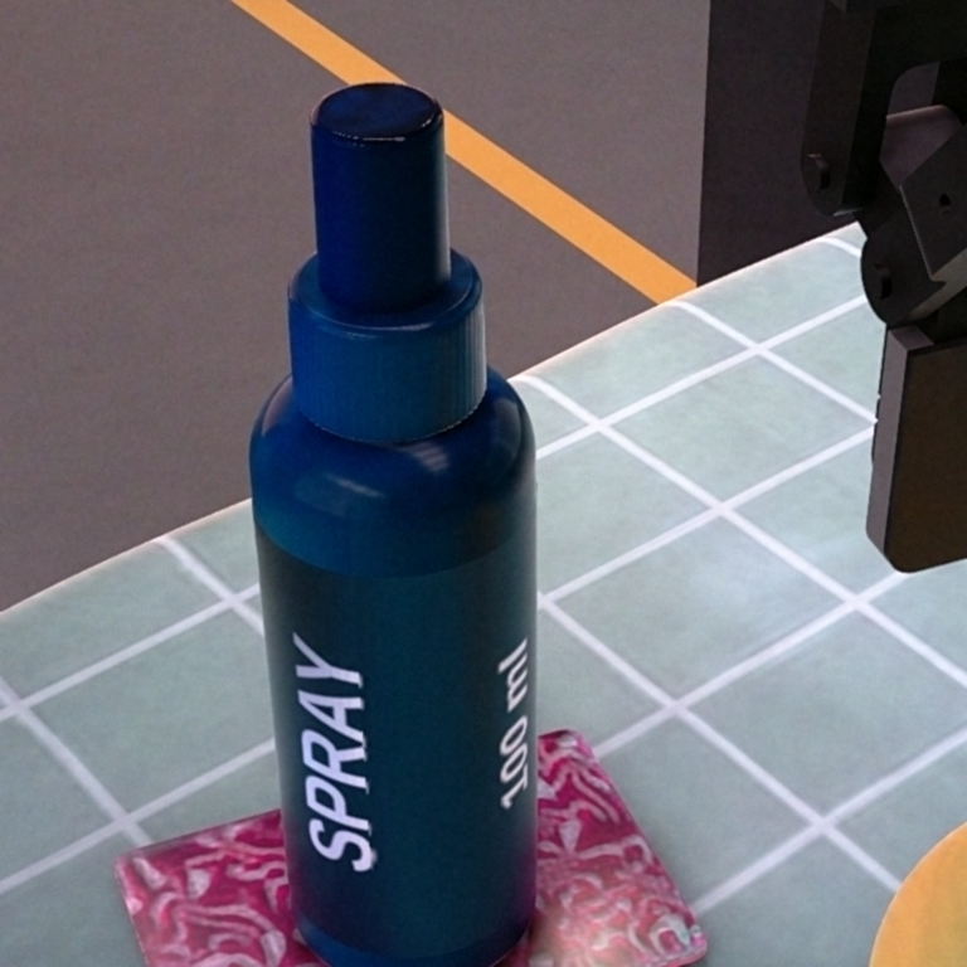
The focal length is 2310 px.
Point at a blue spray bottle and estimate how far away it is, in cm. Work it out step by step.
Location: (418, 698)
Edge pixels: (261, 613), (537, 604)
Span in pixels = √((537 − 261)² + (613 − 604)²) = 276 px
Physical span ≈ 4.0 cm
Distance = focal length × physical span / span in pixels = 2310 × 4.0 / 276 = 33.5 cm
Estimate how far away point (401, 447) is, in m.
0.310
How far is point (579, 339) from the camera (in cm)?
178.2
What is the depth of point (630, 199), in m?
1.950
